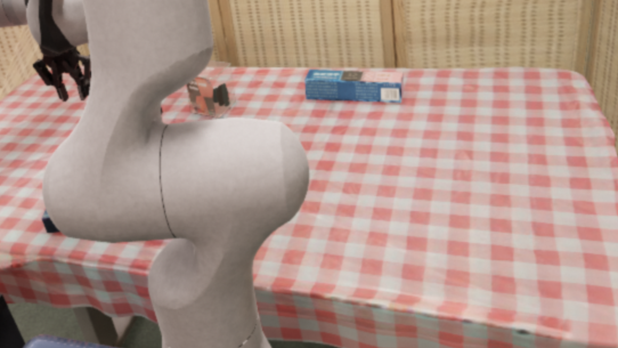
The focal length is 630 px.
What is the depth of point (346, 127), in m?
1.29
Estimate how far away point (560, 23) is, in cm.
162.2
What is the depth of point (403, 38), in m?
1.71
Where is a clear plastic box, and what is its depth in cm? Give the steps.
Pixel: (208, 99)
Edges: (188, 97), (233, 89)
Size in pixels = sqrt((233 - 188)^2 + (97 - 89)^2) = 46 px
Physical size: about 10.4 cm
Depth = focal length * physical size / size in pixels = 630 * 10.4 / 46 = 142.4 cm
